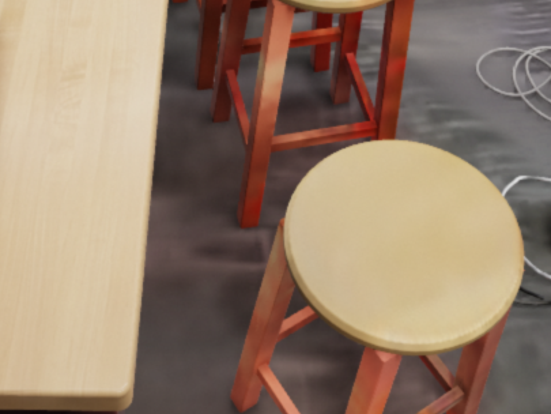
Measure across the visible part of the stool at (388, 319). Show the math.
True size ≈ 37.6 cm
Edge pixels: (262, 277), (494, 355)
Size in the image = √((494 − 262)² + (355 − 277)²) = 245 px
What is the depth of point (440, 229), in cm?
145.3
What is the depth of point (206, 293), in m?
2.059
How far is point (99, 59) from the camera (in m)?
1.195
